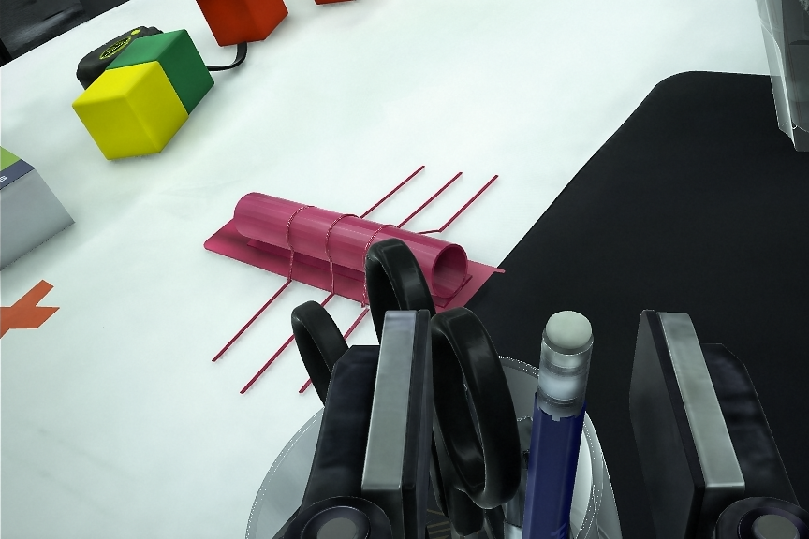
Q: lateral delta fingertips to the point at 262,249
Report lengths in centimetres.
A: left 13.1
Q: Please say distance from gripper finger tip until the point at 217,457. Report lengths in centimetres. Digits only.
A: 28.5
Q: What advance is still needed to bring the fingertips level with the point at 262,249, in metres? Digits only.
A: 0.308
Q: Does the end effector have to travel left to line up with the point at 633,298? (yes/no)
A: No
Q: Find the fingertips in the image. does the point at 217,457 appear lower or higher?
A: Lower
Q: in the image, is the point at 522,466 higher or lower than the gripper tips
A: Lower
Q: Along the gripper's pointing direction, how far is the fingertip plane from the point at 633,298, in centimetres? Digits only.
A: 20.0
